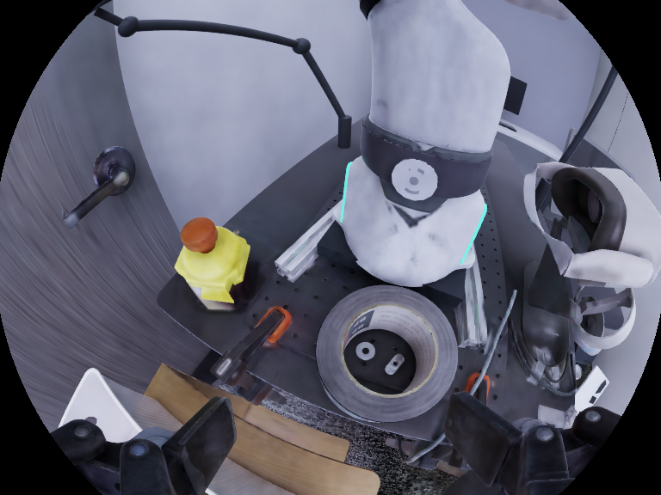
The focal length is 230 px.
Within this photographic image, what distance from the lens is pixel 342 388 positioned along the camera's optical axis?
0.479 ft

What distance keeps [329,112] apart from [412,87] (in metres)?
1.421

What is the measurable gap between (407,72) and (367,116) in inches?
2.70

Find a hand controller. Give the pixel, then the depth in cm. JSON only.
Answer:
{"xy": [578, 333], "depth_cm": 13.6}

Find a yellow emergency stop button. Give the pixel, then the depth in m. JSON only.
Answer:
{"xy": [215, 273], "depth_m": 0.215}

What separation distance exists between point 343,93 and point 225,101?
1.078 metres

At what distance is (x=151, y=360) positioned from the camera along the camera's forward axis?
0.474m

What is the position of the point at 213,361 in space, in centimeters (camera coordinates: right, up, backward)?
(-45.9, -44.9, -75.9)

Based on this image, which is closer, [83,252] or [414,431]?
[414,431]

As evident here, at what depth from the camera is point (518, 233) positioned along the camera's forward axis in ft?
1.156

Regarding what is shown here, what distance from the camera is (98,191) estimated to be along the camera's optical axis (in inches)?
8.65

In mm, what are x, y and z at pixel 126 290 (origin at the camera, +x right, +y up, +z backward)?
(-458, -97, -371)

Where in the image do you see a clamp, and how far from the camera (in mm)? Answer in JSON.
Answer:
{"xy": [227, 373], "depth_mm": 166}

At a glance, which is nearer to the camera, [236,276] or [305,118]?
[236,276]

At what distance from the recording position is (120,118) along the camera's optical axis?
0.791ft

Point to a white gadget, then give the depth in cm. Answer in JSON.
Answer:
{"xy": [581, 198], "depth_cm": 17.1}

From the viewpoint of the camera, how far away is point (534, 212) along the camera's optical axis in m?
0.184

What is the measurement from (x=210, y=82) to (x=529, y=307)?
93.1 cm

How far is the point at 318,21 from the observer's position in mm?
787

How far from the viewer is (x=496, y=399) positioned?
16.2 centimetres

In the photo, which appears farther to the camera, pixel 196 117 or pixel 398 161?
pixel 196 117
